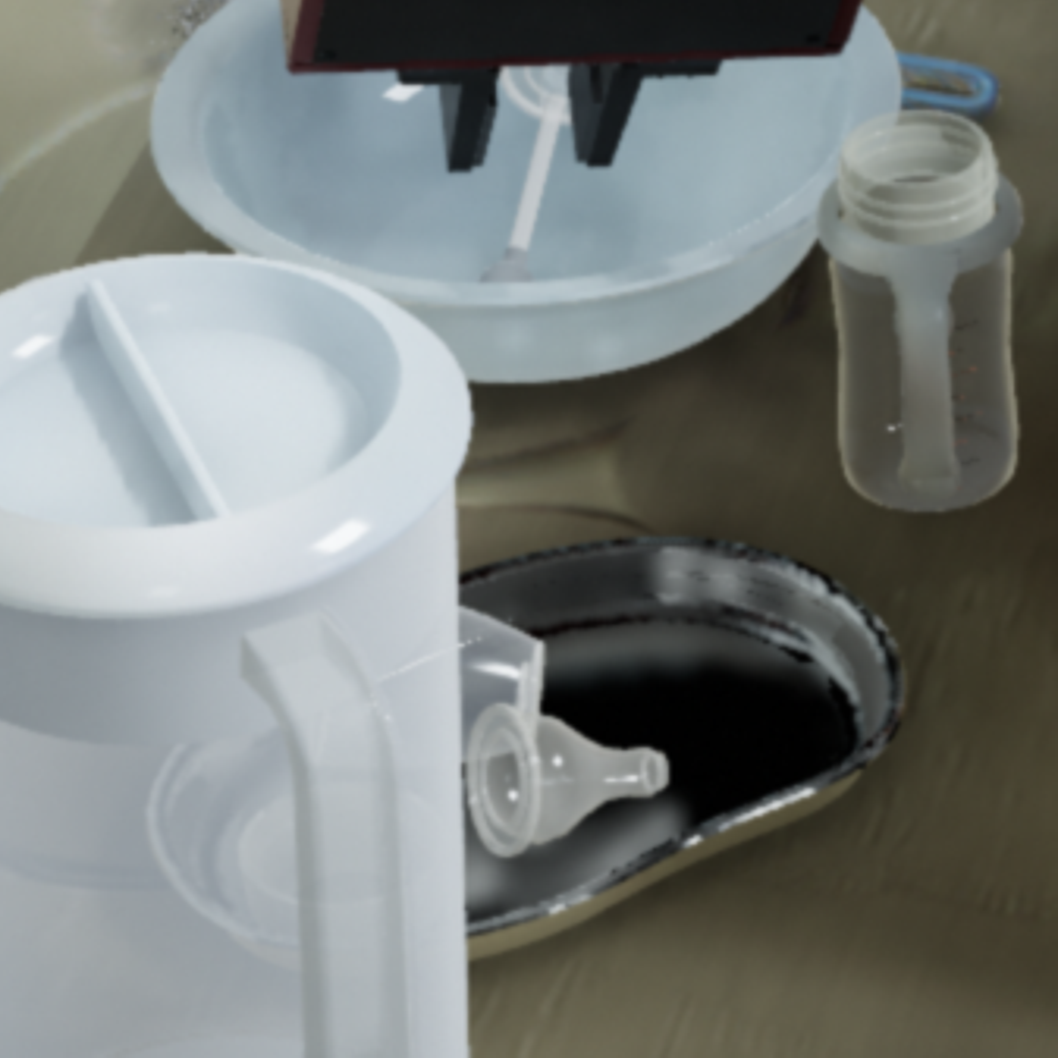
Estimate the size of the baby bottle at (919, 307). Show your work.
True size ≈ 10.4 cm
Opposite edges: (919, 109), (919, 510)
Size in pixels = 510 − 109 = 401 px
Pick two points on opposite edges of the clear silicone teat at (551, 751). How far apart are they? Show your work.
True size ≈ 2.8 cm
Opposite edges: (534, 712), (581, 818)
Size in pixels = √((581 − 534)² + (818 − 712)²) = 116 px
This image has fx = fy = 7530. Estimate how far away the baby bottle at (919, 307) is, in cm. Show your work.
Depth = focal length × true size ÷ size in pixels = 7530 × 10.4 ÷ 401 = 195.3 cm
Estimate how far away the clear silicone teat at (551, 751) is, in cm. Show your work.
Depth = focal length × true size ÷ size in pixels = 7530 × 2.8 ÷ 116 = 181.8 cm
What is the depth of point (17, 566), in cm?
159.4
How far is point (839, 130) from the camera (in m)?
2.049
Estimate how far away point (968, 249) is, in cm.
192.0
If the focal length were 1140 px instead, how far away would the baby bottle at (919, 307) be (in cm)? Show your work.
Depth = focal length × true size ÷ size in pixels = 1140 × 10.4 ÷ 401 = 29.6 cm
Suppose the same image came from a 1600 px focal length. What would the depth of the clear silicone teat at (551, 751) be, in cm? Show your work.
Depth = focal length × true size ÷ size in pixels = 1600 × 2.8 ÷ 116 = 38.6 cm
